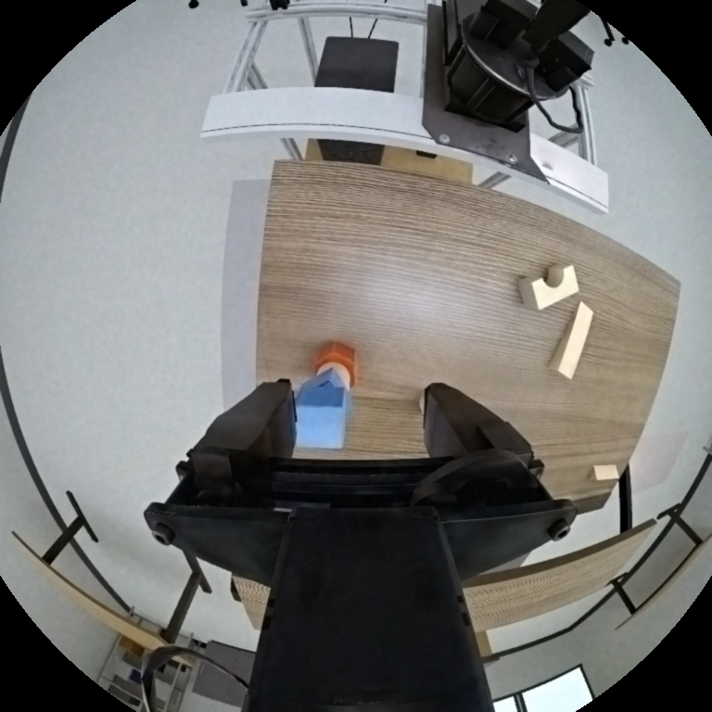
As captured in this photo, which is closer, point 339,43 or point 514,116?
point 514,116

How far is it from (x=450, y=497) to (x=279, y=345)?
0.837 ft

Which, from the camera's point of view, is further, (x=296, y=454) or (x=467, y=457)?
(x=296, y=454)

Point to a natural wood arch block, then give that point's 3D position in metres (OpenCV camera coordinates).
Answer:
[542,292], at (0.184, -0.062, 0.237)

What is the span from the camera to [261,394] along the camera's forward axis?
94mm

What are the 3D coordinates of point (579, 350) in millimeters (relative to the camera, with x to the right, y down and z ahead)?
(266, -6, 270)

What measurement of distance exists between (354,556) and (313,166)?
0.963ft

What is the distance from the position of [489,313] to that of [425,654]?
0.967 feet

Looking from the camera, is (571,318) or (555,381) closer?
(571,318)

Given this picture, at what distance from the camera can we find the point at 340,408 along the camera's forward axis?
159 mm

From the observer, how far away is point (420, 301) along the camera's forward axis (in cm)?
27.1

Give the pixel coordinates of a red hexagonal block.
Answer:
(338, 351)

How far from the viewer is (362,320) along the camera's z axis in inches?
10.88

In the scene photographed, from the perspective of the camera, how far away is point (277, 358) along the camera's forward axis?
28.7 cm

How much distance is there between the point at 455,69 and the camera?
0.162 meters

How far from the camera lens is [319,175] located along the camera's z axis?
237 mm

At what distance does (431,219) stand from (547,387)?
23.9 centimetres

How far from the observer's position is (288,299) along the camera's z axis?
10.67 inches

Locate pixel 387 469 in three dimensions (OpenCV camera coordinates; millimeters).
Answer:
(8, 29, 70)
